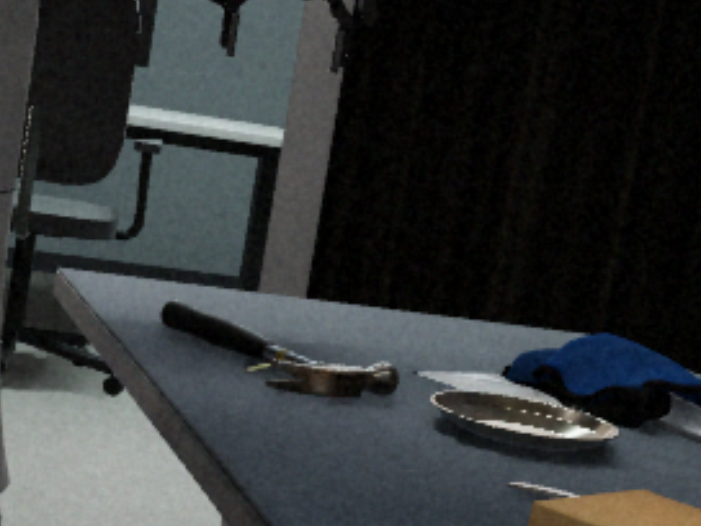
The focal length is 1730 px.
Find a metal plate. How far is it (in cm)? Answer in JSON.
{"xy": [563, 424], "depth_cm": 129.2}
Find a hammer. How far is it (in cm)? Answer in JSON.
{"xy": [233, 336], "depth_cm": 138.7}
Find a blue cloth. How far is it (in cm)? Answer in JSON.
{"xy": [588, 372], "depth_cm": 141.0}
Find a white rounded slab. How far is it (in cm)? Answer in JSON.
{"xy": [679, 413], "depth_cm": 142.0}
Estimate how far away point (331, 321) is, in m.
1.67
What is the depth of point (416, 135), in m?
2.16
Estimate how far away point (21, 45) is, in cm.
76.6
